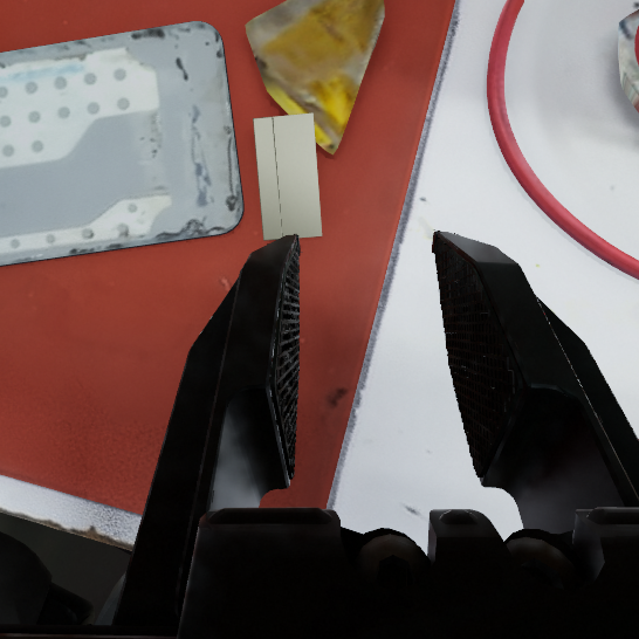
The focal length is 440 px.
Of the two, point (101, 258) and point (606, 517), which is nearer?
point (606, 517)

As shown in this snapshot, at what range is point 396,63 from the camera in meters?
0.14

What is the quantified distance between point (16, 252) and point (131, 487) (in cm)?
8.8

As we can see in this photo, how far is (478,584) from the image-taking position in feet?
0.09

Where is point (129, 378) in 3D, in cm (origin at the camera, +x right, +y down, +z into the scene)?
(-6.4, 2.0, 14.8)

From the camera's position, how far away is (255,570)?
0.089ft

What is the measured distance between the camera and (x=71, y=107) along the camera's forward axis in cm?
14.8

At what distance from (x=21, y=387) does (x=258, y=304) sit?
125 millimetres

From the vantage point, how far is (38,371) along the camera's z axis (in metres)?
0.15

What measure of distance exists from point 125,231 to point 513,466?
0.438 ft

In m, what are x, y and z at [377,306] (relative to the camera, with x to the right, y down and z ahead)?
(0.019, -0.005, 0.145)

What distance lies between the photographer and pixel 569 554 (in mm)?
30

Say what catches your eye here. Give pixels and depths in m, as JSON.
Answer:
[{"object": "grey phone back cover", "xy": [28, 153], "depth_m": 0.149}, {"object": "pale grey rectangular plate", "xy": [280, 145], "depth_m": 0.140}, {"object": "yellow packet", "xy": [328, 68], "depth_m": 0.139}]

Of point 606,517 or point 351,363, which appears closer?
point 606,517

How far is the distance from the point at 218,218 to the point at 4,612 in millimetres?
202

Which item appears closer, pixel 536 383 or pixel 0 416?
pixel 536 383

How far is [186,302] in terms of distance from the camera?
0.15m

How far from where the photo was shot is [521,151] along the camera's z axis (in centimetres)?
14.1
